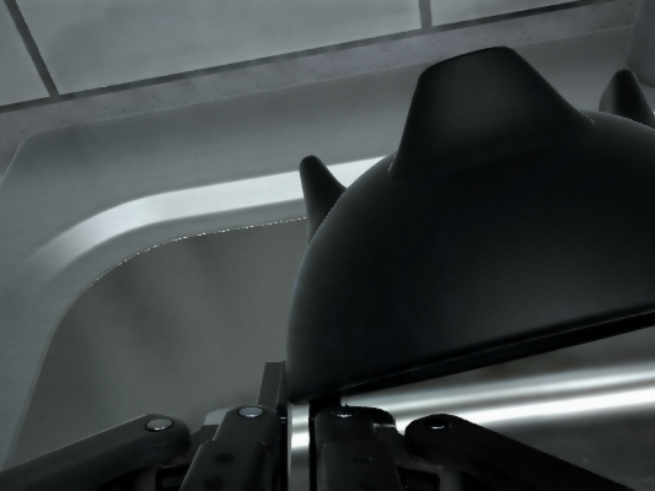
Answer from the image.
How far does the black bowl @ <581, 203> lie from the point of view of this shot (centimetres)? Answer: 14.0
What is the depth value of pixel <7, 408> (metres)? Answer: 0.253
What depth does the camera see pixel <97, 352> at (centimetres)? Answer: 30.2
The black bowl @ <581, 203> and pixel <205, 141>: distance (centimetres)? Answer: 22.8
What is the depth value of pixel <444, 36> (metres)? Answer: 0.388
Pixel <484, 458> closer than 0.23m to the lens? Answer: Yes.
